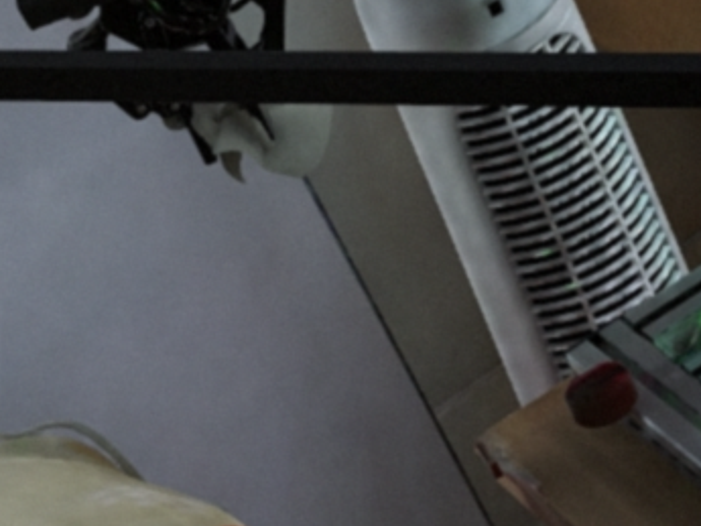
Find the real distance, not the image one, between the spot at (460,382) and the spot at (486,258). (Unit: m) 0.91 m
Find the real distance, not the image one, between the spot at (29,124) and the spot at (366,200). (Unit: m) 0.37 m
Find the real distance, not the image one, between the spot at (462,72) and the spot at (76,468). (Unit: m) 1.10 m
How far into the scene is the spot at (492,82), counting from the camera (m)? 2.11 m
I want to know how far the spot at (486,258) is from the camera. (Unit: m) 3.09 m
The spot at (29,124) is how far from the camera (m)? 3.64 m
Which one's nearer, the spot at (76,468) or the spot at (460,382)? The spot at (76,468)
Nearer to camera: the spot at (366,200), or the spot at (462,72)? The spot at (462,72)
